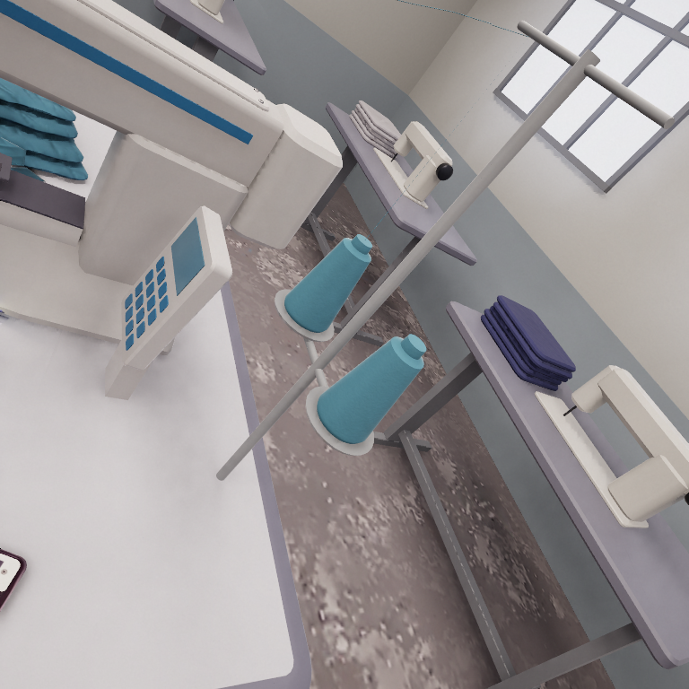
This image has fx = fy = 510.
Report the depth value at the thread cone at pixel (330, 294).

23.3 inches.

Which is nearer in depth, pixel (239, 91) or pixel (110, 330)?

Pixel (239, 91).

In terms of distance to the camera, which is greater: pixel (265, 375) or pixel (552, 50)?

Pixel (265, 375).

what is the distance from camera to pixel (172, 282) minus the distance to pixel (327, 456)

-56.5 inches.

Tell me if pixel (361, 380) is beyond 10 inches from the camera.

Yes.

